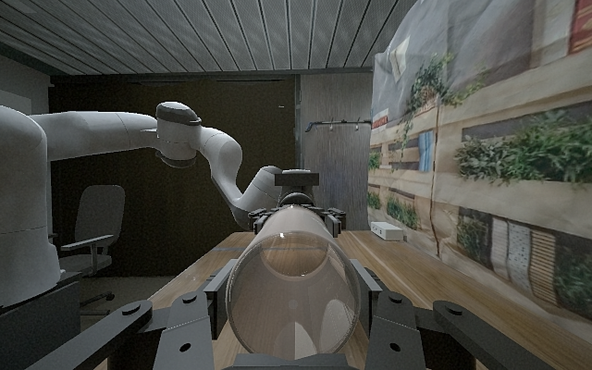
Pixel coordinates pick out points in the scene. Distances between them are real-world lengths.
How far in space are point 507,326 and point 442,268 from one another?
0.627ft

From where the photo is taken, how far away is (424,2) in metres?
0.52

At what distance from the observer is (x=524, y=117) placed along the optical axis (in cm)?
30.8

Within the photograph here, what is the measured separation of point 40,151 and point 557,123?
3.099 feet

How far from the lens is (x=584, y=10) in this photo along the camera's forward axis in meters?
0.24

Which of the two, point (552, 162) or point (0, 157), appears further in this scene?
point (0, 157)

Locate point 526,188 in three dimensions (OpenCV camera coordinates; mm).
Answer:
(405, 6, 301)

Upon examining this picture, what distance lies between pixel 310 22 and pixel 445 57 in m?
1.42

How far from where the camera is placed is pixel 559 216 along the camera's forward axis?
0.857 ft

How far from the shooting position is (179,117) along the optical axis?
521 millimetres

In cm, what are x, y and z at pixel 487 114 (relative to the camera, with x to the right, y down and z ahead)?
(40.6, -15.0, 36.3)

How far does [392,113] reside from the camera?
752 millimetres

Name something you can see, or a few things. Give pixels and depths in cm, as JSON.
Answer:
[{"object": "translucent beaker", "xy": [283, 275], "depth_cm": 8.3}, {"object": "white box", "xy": [392, 232], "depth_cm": 67.7}]

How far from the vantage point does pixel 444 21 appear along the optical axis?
0.44 meters

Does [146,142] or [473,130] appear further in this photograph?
[146,142]

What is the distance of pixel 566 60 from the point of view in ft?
0.83

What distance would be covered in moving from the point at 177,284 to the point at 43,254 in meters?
0.30

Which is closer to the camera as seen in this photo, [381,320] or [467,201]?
[381,320]
